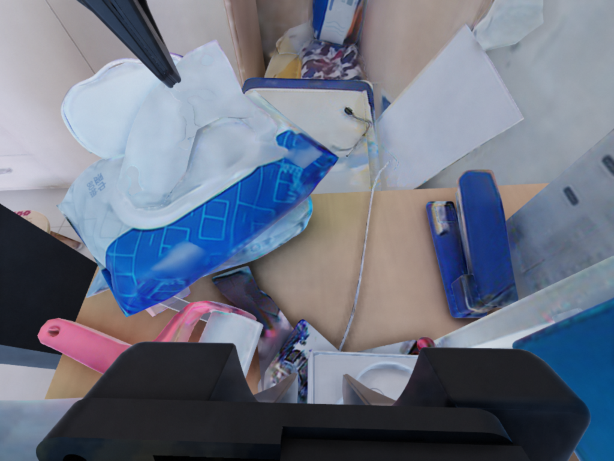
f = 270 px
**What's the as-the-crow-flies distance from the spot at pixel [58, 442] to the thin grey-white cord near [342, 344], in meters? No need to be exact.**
0.20 metres

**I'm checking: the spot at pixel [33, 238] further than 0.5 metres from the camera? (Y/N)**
N

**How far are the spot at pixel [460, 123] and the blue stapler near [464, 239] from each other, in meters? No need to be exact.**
0.20 metres

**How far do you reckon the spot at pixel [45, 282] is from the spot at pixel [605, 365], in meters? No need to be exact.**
0.52 metres

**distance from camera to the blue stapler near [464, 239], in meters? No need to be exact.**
0.24 metres

